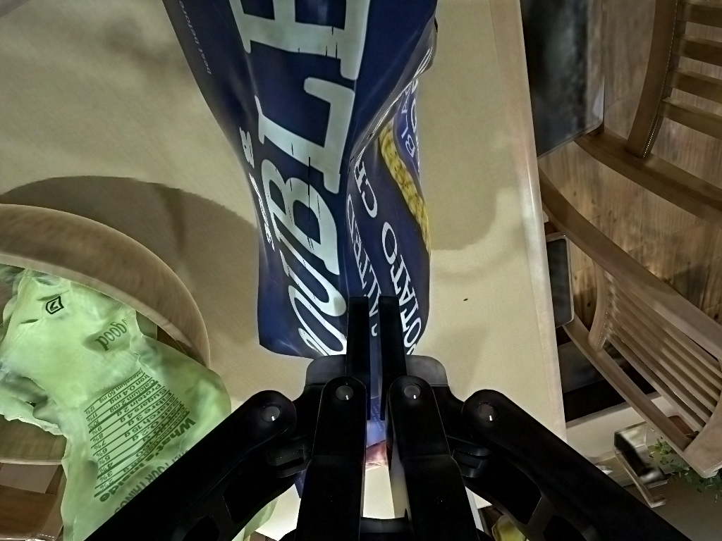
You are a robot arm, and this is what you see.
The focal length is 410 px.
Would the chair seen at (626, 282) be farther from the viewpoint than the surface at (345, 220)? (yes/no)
Yes
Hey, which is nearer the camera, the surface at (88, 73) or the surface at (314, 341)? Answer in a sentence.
Between the surface at (88, 73) and the surface at (314, 341), the one closer to the camera is the surface at (314, 341).
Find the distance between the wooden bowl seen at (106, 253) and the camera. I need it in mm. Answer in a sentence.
Seen from the camera, the wooden bowl seen at (106, 253) lies at a depth of 286 mm.
